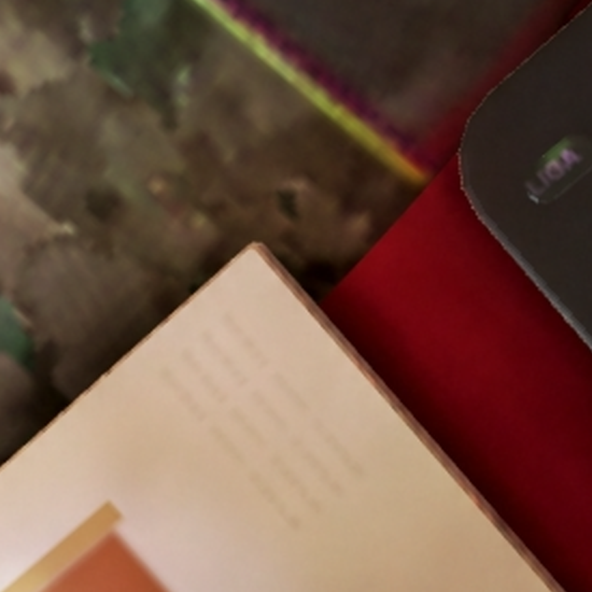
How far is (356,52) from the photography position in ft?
0.495

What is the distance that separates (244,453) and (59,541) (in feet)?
0.091

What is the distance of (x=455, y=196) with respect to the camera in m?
0.149

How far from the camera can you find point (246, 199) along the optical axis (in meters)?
0.157

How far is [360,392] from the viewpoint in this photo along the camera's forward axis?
14.4 centimetres

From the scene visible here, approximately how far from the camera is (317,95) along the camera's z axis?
15.3 cm

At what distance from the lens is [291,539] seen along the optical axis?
5.88 inches

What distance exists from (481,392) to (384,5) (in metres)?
0.049

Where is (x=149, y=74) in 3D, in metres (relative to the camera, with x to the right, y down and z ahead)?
(-0.018, -0.028, 0.156)

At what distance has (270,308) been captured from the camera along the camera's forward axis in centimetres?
14.5

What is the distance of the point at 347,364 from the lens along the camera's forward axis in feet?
0.473

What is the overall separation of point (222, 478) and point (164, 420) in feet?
0.033

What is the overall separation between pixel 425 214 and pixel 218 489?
0.042 m

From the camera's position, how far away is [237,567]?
0.497 feet

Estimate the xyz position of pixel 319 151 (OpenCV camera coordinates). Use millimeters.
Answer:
(3, -18, 154)

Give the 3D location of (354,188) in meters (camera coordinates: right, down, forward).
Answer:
(0.007, -0.013, 0.154)
